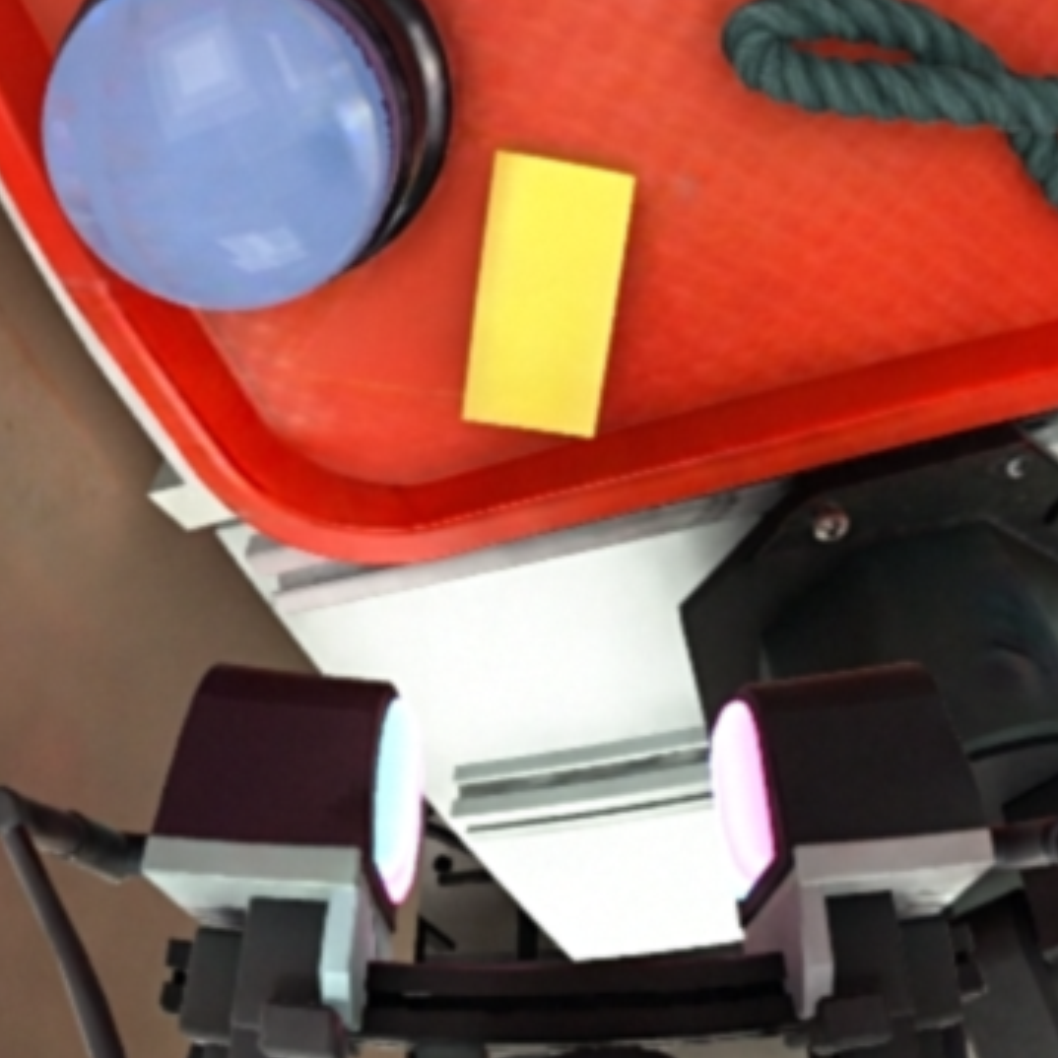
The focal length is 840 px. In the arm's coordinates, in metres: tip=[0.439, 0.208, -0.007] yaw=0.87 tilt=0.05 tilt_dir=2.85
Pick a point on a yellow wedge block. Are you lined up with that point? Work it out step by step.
Yellow wedge block: pixel (554, 364)
Going straight down, the gripper lands at: (562, 349)
Error right in the image ≈ -0.002 m
Error up in the image ≈ -0.003 m
Image right, in the arm's axes = (cos(yaw), sin(yaw)) = (cos(0.87), sin(0.87)) = (0.645, 0.764)
Image up, in the arm's axes = (-sin(yaw), cos(yaw)) = (-0.764, 0.645)
Move = error right × image right + error up × image up = -0.002 × (0.645, 0.764) + (-0.003) × (-0.764, 0.645) = (0.001, -0.003) m
Target = tip + move = (0.439, 0.208) + (0.001, -0.003) = (0.440, 0.205) m
Length of the move = √(0.001² + (-0.003)²) = 0.003 m
Lined up (within 0.02 m)? 0.003 < 0.02, so yes
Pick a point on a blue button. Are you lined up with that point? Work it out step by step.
Blue button: pixel (294, 113)
Going straight down, the gripper lands at: (562, 349)
Error right in the image ≈ -0.046 m
Error up in the image ≈ 0.063 m
Image right, in the arm's axes = (cos(yaw), sin(yaw)) = (cos(0.87), sin(0.87)) = (0.645, 0.764)
Image up, in the arm's axes = (-sin(yaw), cos(yaw)) = (-0.764, 0.645)
Move = error right × image right + error up × image up = -0.046 × (0.645, 0.764) + 0.063 × (-0.764, 0.645) = (-0.078, 0.005) m
Target = tip + move = (0.439, 0.208) + (-0.078, 0.005) = (0.361, 0.213) m
Length of the move = √((-0.078)² + 0.005²) = 0.078 m
Lined up (within 0.02 m)? 0.078 ≥ 0.02, so no
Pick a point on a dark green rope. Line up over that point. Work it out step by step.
Dark green rope: pixel (967, 87)
Going straight down, the gripper lands at: (562, 349)
Error right in the image ≈ 0.079 m
Error up in the image ≈ 0.069 m
Image right, in the arm's axes = (cos(yaw), sin(yaw)) = (cos(0.87), sin(0.87)) = (0.645, 0.764)
Image up, in the arm's axes = (-sin(yaw), cos(yaw)) = (-0.764, 0.645)
Move = error right × image right + error up × image up = 0.079 × (0.645, 0.764) + 0.069 × (-0.764, 0.645) = (-0.002, 0.105) m
Target = tip + move = (0.439, 0.208) + (-0.002, 0.105) = (0.437, 0.313) m
Length of the move = √((-0.002)² + 0.105²) = 0.105 m
Lined up before moving (within 0.02 m)? 0.105 ≥ 0.02, so no
